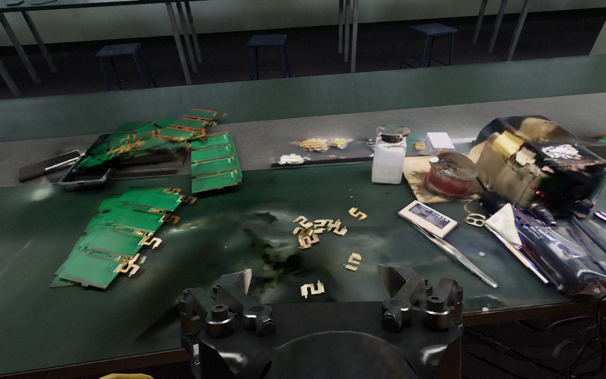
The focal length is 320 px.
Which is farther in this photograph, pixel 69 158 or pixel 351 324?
pixel 69 158

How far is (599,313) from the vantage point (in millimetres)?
363

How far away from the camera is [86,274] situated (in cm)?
43.4

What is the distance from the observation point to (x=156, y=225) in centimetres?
50.3

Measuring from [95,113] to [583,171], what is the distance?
41.71 inches

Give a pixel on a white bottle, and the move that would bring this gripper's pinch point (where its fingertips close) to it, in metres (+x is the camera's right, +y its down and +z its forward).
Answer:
(392,167), offset (0.146, -0.095, 0.323)

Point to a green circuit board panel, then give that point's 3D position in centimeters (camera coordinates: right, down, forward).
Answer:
(224, 164), at (-15.1, -4.7, 61.8)

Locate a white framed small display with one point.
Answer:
[419,211]

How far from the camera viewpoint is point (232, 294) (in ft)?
0.439

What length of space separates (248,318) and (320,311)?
31mm

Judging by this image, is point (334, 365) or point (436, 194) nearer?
point (334, 365)

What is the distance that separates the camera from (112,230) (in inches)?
19.68

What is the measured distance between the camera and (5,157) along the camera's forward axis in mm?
703

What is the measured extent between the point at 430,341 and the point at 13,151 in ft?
3.081

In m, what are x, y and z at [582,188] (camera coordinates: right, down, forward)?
(0.394, -0.002, 0.453)

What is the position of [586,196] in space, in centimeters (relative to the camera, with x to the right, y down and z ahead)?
(41.3, 1.0, 46.7)

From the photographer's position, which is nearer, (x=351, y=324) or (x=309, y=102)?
(x=351, y=324)

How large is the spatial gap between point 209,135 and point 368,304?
2.130ft

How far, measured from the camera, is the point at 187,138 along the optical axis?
2.260 feet

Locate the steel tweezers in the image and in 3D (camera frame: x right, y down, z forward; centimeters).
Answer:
(492, 283), at (23.8, 11.7, 40.1)

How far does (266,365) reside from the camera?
9.0 cm
